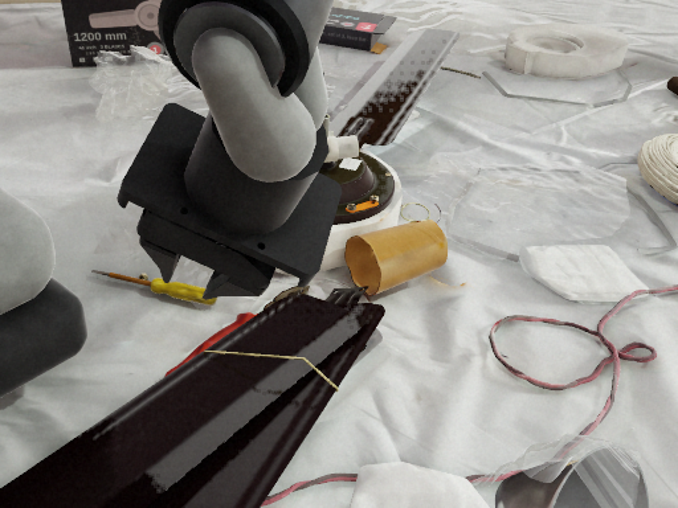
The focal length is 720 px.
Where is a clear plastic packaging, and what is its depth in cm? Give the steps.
Location: (542, 209)
Opposite edges: (442, 207), (628, 214)
Apparent size = √((628 − 442)² + (214 − 207)²) = 186 px
True size ≈ 25.5 cm
Depth = focal length × true size / apparent size = 720 × 25.5 / 186 = 98.7 cm
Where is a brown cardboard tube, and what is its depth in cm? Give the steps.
Location: (380, 259)
Opposite edges: (349, 270), (444, 236)
Apparent size = √((444 − 349)² + (270 − 236)²) = 101 px
True size ≈ 11.8 cm
Depth = focal length × true size / apparent size = 720 × 11.8 / 101 = 84.1 cm
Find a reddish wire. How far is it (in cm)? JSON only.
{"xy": [592, 425], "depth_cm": 65.7}
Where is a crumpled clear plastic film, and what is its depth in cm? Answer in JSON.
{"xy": [123, 77], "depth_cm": 109.6}
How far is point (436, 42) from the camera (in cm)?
131.2
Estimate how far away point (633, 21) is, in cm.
180.7
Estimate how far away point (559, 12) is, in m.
1.825
